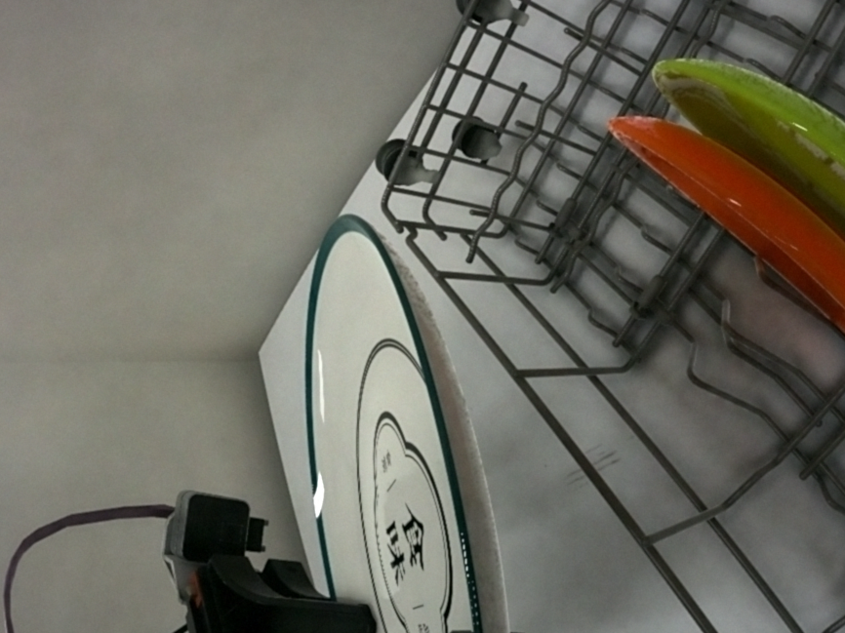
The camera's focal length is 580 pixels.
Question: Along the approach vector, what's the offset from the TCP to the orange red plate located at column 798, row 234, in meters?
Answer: approximately 0.060m

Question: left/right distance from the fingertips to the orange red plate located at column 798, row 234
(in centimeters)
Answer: 8.1cm to the right

